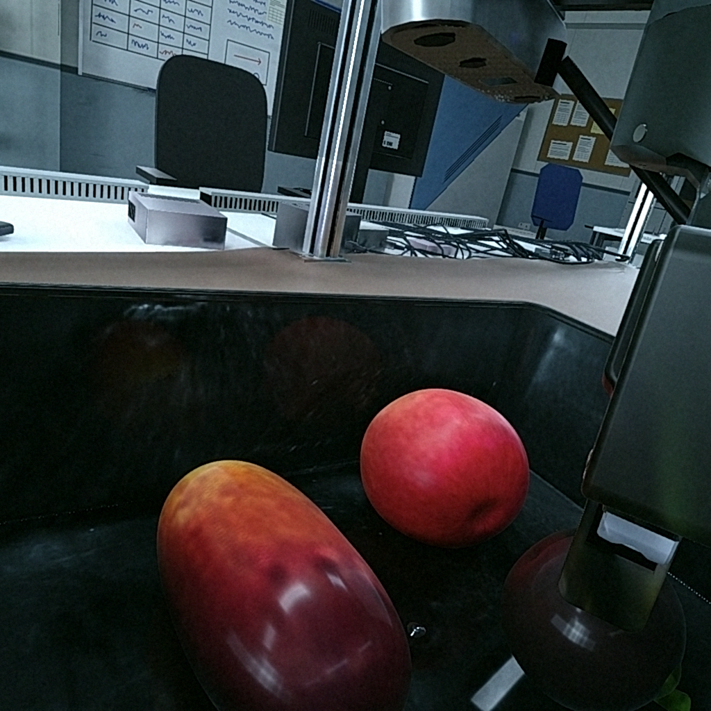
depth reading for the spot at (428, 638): 219 millimetres
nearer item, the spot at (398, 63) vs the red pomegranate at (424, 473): the red pomegranate at (424, 473)
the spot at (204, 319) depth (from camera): 247 millimetres
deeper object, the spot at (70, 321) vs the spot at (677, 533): the spot at (70, 321)
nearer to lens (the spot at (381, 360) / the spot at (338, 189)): the spot at (381, 360)
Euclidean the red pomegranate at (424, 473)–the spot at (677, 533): 129 millimetres
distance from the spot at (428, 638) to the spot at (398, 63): 1622 millimetres
